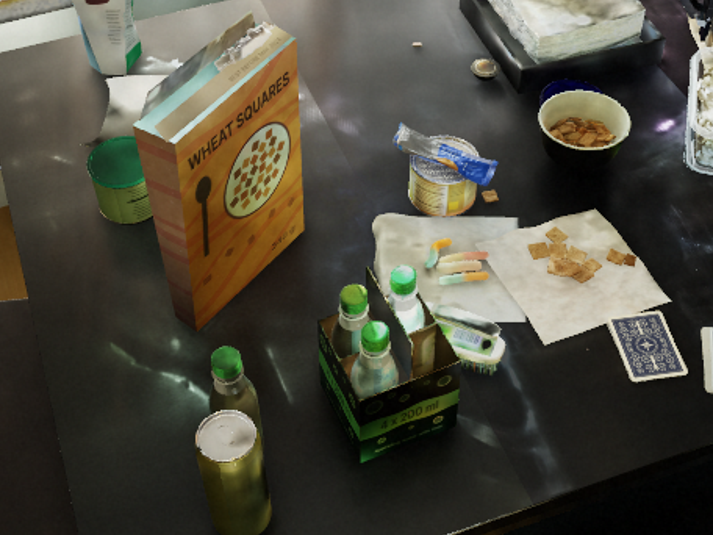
deeper object, the orange cereal box at column 244, row 169 vs the point at column 107, row 152	The point at column 107, row 152
the point at column 357, row 332 depth from viewpoint	3.4 feet
estimated 3D distance, the serviette at column 543, row 305 to the orange cereal box at column 244, row 169	1.2 feet
camera proximity the point at column 429, row 343 vs the point at column 541, row 118	The point at column 429, row 343
camera-to-point at column 641, row 8 distance	4.8 feet
d(the point at column 429, row 343, the point at column 357, row 332)	0.3 feet
